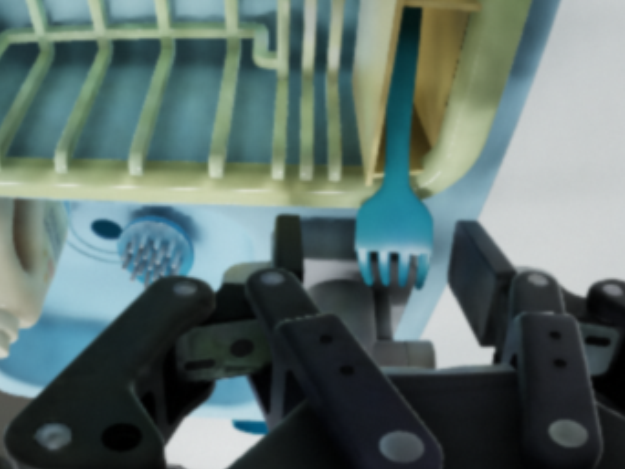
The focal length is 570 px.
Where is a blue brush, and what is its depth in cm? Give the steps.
Location: (150, 245)
Edges: (120, 259), (189, 237)
Size in the image = sqrt((189 - 120)^2 + (259 - 237)^2) = 72 px
True size: about 3.6 cm
Depth = focal length * true size / size in the image = 570 * 3.6 / 72 = 28.5 cm
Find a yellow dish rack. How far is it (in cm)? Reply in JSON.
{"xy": [461, 52], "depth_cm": 13.9}
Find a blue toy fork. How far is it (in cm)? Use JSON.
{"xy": [399, 227], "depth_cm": 16.8}
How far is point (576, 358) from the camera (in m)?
0.085
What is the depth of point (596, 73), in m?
0.258
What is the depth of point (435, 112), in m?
0.163
